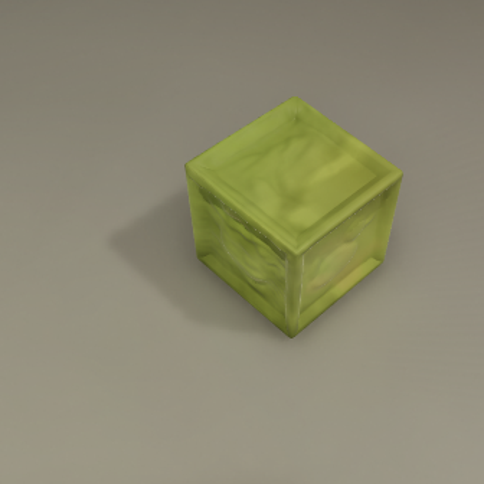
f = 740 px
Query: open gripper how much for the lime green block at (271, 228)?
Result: About 0.078 m
